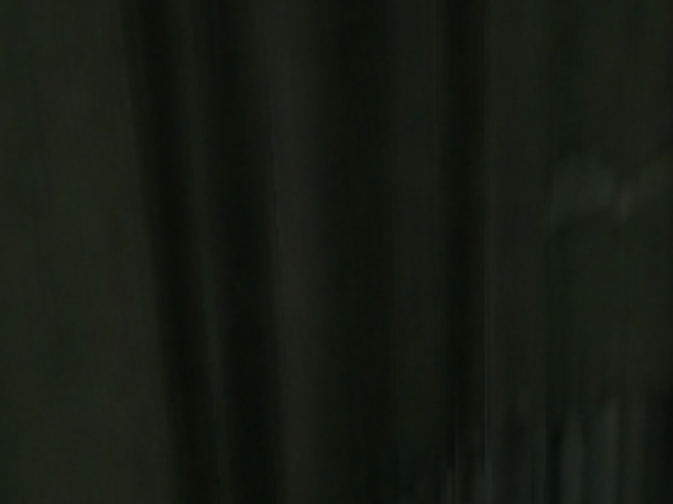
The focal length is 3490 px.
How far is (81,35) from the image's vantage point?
71.1cm

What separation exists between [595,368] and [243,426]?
120 mm

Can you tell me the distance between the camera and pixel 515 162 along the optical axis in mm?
831

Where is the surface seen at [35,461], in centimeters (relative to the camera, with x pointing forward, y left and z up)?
(78.6, 6.8, -4.7)

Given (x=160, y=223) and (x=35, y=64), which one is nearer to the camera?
(x=35, y=64)

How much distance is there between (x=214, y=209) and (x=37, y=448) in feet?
0.223

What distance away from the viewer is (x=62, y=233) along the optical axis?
29.25 inches

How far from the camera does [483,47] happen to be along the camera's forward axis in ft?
2.606

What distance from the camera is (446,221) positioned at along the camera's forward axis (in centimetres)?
82.9

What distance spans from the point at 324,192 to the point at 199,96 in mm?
56

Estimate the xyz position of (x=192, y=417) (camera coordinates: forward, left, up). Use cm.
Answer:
(81.3, 3.4, -3.8)

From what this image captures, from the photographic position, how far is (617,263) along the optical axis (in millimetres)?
883

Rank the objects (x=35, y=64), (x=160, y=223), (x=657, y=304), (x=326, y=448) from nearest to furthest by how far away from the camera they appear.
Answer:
(x=35, y=64)
(x=160, y=223)
(x=326, y=448)
(x=657, y=304)

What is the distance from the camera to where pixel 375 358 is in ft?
2.766

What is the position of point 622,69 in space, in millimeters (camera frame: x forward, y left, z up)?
(833, -68, 43)

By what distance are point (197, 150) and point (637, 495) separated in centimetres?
25.3

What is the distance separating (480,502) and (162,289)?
164mm

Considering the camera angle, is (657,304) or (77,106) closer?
(77,106)

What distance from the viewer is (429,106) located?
0.795 m

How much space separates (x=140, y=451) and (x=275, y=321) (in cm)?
4.3

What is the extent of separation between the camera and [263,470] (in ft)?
2.762

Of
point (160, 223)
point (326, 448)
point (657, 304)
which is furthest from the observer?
point (657, 304)

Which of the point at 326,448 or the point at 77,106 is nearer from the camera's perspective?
the point at 77,106
